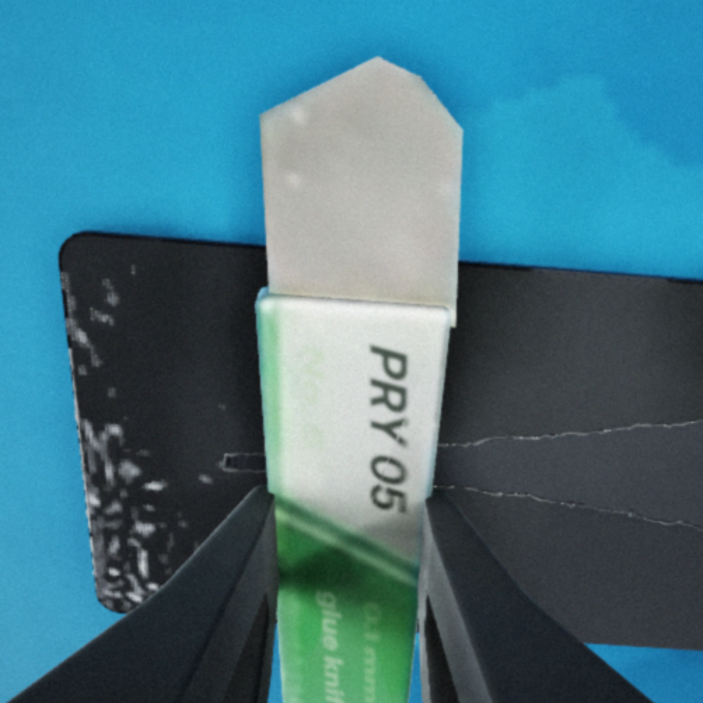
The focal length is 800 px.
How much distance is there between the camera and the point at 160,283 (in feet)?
0.35

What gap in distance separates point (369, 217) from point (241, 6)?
0.03 m

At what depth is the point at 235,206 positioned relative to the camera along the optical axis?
10.4 centimetres

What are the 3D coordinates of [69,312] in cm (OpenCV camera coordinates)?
(-3.9, -0.5, 10.9)

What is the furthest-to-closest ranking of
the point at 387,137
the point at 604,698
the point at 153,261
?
the point at 153,261, the point at 387,137, the point at 604,698

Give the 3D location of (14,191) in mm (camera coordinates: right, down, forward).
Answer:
(-44, -21, 103)

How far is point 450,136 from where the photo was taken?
0.08 m

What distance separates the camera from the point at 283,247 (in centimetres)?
9.0

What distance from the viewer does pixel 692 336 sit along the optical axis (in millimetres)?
110

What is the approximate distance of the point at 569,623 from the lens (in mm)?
140

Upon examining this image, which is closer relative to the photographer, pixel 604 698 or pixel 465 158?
pixel 604 698

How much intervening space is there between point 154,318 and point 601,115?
6.4 cm

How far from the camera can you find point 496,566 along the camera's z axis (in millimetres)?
85

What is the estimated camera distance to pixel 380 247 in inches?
3.52

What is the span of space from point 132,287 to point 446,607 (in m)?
0.06

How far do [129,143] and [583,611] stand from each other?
10.6cm

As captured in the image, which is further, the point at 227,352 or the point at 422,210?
the point at 227,352

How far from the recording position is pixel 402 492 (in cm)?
10.6

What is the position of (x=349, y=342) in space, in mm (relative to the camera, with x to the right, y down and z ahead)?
(0, -1, 94)

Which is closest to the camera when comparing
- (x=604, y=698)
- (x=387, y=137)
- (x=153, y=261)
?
(x=604, y=698)

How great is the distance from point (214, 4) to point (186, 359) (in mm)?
47

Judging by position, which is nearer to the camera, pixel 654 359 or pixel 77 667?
pixel 77 667
